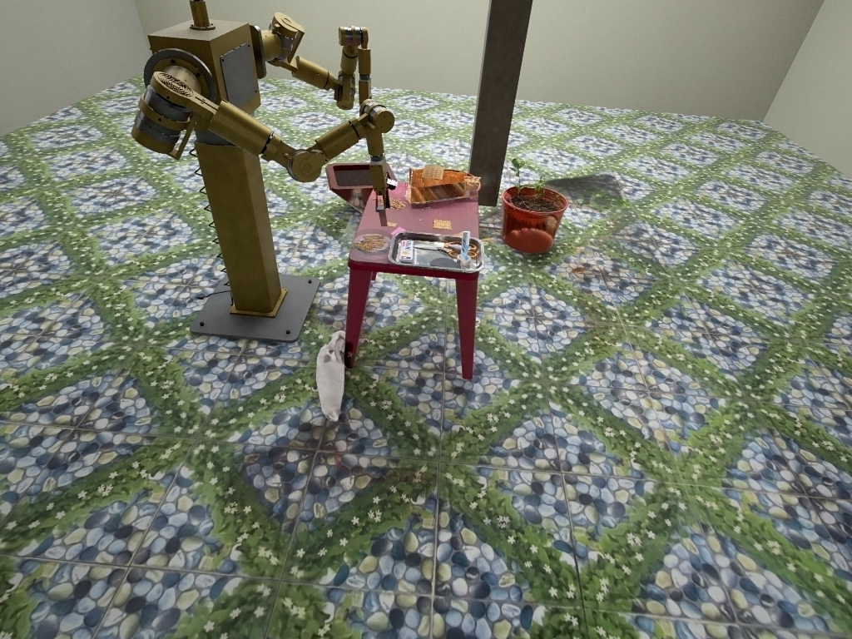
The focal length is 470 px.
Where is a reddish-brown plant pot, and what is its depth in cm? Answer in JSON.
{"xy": [525, 214], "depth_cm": 239.1}
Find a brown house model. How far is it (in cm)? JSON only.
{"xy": [440, 183], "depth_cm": 187.4}
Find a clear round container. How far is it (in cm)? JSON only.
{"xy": [354, 239], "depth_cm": 159.9}
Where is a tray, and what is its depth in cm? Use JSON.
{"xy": [422, 255], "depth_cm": 154.8}
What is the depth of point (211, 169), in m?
1.59
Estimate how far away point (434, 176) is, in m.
1.86
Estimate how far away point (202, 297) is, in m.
2.06
